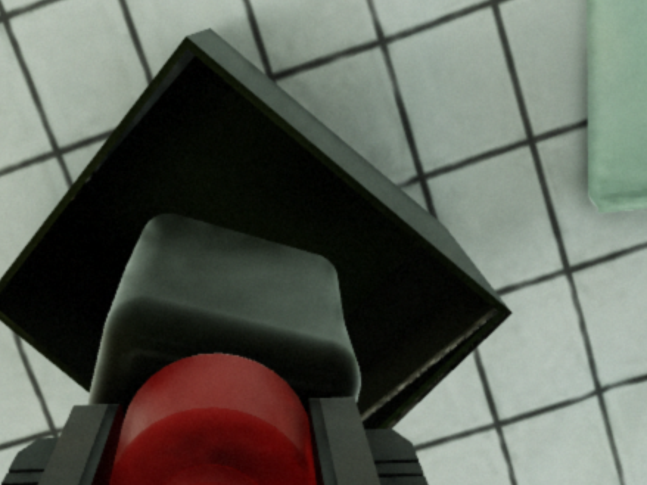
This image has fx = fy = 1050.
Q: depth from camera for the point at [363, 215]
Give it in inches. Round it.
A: 14 in or so.
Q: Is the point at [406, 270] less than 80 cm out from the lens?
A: yes
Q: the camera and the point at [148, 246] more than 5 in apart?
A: yes
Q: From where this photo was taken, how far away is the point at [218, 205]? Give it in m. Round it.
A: The depth is 0.35 m.
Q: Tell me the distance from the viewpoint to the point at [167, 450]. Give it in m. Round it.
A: 0.13 m from the camera.
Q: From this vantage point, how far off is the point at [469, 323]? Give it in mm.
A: Roughly 262 mm.
